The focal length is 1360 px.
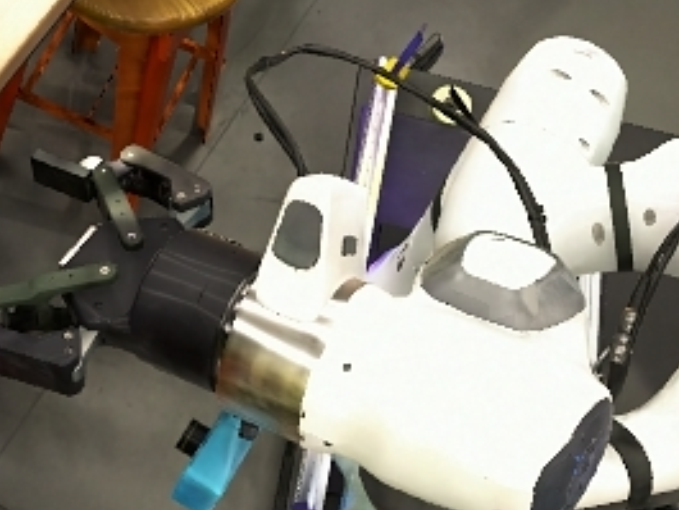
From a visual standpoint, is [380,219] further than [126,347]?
Yes

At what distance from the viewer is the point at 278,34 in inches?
103.66

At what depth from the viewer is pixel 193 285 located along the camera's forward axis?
67.0 centimetres

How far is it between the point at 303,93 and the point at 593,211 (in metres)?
1.572

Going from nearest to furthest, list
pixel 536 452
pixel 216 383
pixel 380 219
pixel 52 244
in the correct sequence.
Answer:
pixel 536 452 → pixel 216 383 → pixel 380 219 → pixel 52 244

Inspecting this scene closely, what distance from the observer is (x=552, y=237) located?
1.073m

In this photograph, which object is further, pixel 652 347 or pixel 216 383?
pixel 652 347

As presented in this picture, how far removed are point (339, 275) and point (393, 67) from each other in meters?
0.887

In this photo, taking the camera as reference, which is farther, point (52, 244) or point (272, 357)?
point (52, 244)

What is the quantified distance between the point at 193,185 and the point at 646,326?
2.949 feet

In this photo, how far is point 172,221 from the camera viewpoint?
730 mm

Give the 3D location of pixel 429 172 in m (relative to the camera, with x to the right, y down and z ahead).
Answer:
(0.101, -0.092, 1.529)

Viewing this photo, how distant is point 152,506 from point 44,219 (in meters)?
0.529

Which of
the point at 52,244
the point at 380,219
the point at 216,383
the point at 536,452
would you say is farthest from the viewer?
the point at 52,244

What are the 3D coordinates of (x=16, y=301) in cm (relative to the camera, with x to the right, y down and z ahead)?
(-16.2, 2.3, 69.0)

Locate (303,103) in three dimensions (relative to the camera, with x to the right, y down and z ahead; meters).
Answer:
(-0.068, -0.287, 2.585)

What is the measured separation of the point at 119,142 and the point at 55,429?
48.3cm

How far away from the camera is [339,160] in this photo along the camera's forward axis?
255.5 centimetres

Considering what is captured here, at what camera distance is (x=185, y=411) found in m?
2.287

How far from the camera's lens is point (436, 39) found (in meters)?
1.649

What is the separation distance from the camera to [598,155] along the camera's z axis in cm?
113.6

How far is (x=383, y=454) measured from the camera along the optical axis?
0.638 meters

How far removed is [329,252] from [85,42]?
1.935 meters
